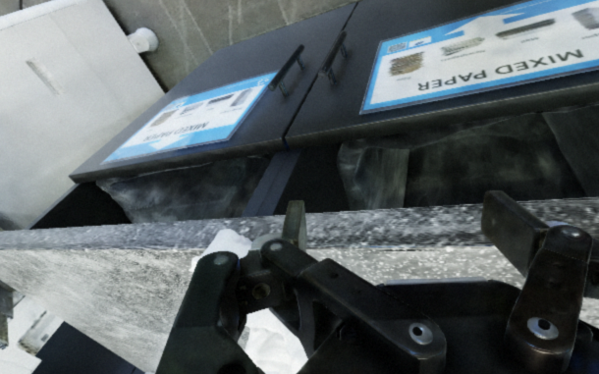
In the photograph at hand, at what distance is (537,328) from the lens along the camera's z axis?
0.224 feet

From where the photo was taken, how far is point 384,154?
22.13 inches

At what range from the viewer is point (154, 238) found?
1.019 ft

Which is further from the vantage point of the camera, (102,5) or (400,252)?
(102,5)

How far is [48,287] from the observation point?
47.9 centimetres

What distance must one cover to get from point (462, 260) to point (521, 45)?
292 millimetres

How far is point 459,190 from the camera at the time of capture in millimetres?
718

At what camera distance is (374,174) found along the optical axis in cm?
51.0

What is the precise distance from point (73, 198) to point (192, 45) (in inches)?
29.19

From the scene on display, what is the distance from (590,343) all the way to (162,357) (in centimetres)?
9.7

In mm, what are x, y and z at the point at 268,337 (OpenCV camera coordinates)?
(-22, 109, 241)

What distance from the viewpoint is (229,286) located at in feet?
0.329

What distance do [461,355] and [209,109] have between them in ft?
1.878

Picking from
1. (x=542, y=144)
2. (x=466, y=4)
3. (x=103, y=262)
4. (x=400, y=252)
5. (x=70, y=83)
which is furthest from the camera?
(x=70, y=83)

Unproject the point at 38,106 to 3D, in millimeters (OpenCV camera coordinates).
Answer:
(-687, -215, 875)

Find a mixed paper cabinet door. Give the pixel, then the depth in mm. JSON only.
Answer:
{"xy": [245, 96], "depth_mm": 558}

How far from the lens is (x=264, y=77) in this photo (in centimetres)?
60.5

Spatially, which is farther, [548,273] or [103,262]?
[103,262]
